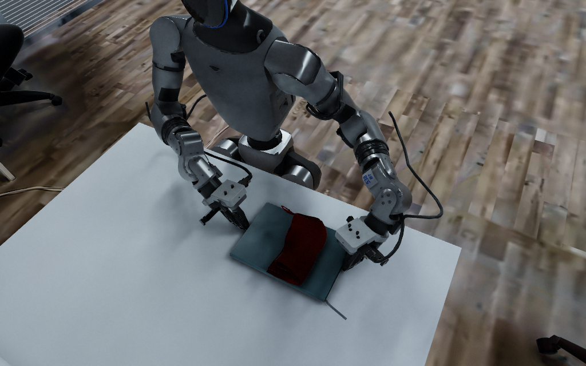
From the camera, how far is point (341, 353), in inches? 26.8
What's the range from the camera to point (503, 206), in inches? 68.8
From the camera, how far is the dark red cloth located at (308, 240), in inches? 30.6
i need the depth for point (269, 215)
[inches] 33.8
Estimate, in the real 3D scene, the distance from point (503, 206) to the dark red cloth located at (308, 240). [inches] 52.5
